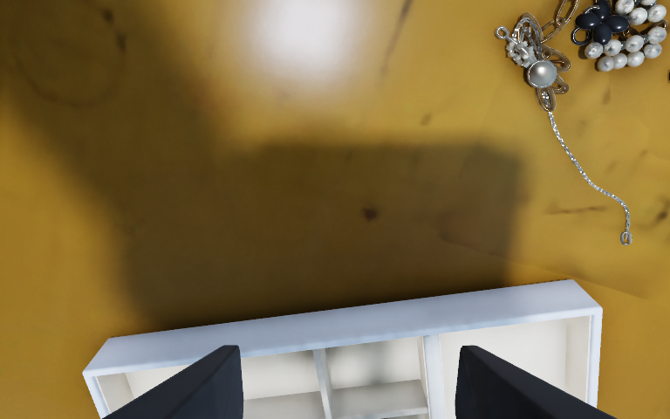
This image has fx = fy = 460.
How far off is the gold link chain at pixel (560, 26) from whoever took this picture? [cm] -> 16.5 centimetres.
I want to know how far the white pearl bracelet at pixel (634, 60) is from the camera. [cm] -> 16.6 centimetres.
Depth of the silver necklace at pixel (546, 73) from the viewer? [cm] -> 16.7 centimetres.
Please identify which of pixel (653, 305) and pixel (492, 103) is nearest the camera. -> Pixel (492, 103).
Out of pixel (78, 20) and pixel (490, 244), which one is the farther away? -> Pixel (490, 244).
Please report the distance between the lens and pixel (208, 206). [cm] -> 19.3 centimetres.
